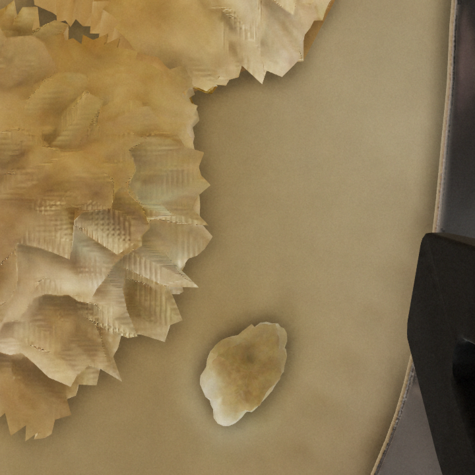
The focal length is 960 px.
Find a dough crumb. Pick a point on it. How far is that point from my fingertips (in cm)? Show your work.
Where the fingertips would meet: at (107, 293), depth ~ 11.6 cm
Dough crumb: at (235, 382), depth ~ 16.0 cm
Ahead = object depth - fingertip depth = 16.0 - 11.6 = 4.4 cm
Right of the fingertips ~ 2.1 cm
Down from the fingertips ~ 1.7 cm
Straight-line distance = sqrt(ahead**2 + right**2 + down**2) = sqrt(4.4**2 + 2.1**2 + 1.7**2) = 5.2 cm
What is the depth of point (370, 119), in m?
0.170
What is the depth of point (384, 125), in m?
0.170
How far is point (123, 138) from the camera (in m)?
0.133
